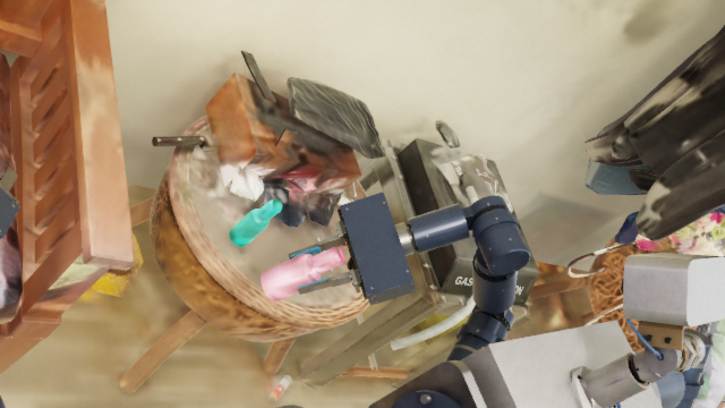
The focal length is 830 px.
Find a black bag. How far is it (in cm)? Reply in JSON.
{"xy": [308, 109], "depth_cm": 160.2}
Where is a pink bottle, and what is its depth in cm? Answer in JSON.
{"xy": [303, 264], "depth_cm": 127.4}
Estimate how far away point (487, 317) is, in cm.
145.4
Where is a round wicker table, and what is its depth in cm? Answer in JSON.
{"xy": [211, 287], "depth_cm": 158.5}
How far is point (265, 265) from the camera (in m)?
1.611
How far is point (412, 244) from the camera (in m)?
1.285
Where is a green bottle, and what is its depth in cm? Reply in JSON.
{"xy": [256, 217], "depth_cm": 154.2}
